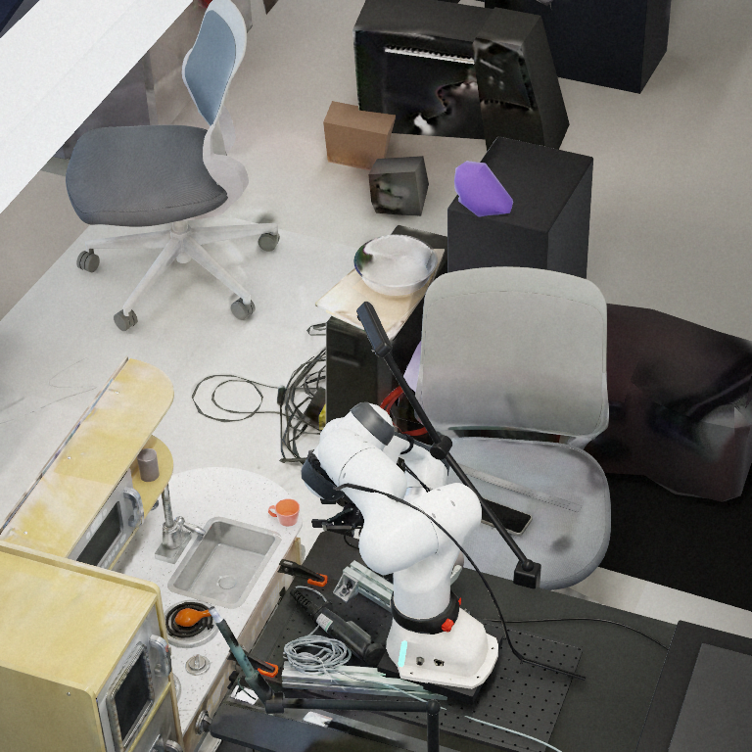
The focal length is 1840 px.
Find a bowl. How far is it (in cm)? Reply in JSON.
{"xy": [399, 265], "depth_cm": 500.0}
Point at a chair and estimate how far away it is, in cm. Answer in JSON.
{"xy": [137, 173], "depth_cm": 555.1}
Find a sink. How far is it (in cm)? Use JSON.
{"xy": [239, 557], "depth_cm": 427.0}
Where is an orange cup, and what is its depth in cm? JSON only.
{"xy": [287, 512], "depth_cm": 427.6}
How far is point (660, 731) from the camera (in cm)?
348.8
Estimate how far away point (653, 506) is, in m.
5.05
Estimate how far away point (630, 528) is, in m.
4.99
